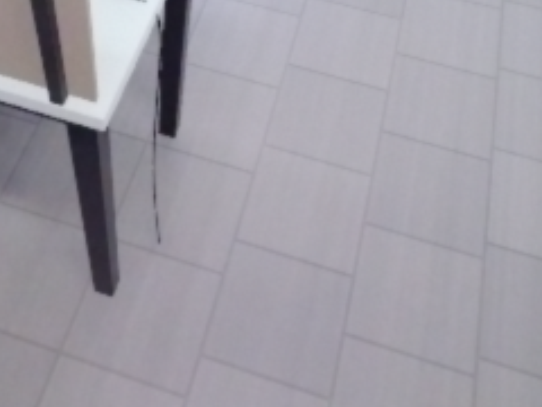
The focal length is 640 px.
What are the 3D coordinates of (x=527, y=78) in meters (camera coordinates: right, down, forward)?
(0.753, -0.382, 2.069)

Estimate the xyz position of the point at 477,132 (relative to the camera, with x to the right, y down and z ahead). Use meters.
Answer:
(0.571, -0.206, 1.937)

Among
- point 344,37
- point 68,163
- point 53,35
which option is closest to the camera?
point 53,35

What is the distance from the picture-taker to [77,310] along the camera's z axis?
147.7cm

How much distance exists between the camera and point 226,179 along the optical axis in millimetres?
1717

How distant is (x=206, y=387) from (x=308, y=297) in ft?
1.09

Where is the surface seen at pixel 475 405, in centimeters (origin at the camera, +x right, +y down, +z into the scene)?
(44.0, 44.5, 156.1)

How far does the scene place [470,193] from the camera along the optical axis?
183.3cm

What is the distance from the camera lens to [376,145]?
185.4cm

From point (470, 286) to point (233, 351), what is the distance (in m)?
0.62

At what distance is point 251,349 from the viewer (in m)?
1.52

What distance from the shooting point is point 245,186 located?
171.8 centimetres

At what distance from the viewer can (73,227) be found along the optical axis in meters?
1.57

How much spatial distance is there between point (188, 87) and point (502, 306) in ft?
3.25

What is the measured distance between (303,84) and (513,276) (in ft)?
2.45

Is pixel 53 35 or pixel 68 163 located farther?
pixel 68 163

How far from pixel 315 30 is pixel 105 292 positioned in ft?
3.49

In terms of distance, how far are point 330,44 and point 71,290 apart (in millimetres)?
1091

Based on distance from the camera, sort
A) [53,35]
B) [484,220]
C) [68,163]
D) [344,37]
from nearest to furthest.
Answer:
[53,35], [68,163], [484,220], [344,37]

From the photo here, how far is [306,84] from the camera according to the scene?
1.92 meters

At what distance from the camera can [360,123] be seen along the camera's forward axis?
74.11 inches

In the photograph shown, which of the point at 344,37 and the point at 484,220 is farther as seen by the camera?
the point at 344,37
